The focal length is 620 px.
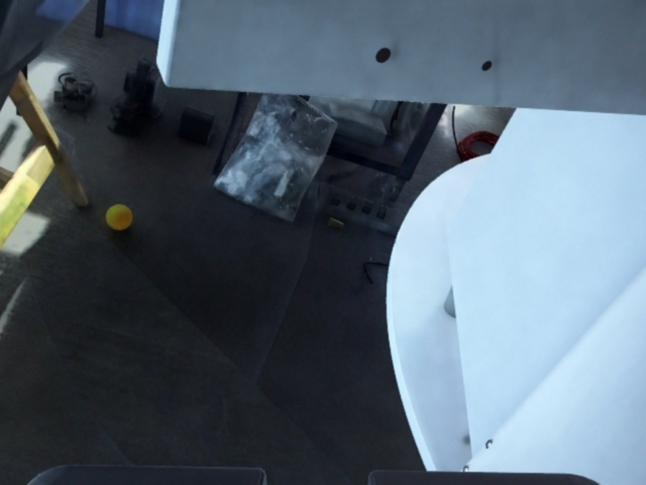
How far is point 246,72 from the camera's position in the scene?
0.434 ft

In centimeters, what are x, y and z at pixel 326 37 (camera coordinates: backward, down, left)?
(-13.4, -4.4, -0.1)

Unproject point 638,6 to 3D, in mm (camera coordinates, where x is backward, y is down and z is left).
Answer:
(-163, -61, -82)

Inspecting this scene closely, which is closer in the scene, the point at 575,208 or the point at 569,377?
the point at 569,377

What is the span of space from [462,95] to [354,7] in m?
0.044

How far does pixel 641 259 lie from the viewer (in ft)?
1.044

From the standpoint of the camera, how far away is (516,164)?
50.6 centimetres

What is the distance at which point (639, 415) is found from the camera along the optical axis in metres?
0.147

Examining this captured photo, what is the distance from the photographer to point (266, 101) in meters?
1.795

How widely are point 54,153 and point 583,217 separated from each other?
55.27 inches

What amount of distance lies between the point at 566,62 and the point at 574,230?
24.3 cm

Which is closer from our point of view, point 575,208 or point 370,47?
point 370,47

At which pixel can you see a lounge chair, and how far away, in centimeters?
(11,29), 74.6 centimeters

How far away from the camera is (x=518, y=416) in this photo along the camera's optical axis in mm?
343

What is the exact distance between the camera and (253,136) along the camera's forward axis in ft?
5.956

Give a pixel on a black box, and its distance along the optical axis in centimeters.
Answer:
[194, 130], 198.6 centimeters

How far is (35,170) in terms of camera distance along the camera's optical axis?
1.420m

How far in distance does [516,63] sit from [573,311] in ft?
0.791

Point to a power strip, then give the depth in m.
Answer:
[361,206], 1.984 m

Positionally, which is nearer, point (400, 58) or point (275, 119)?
point (400, 58)
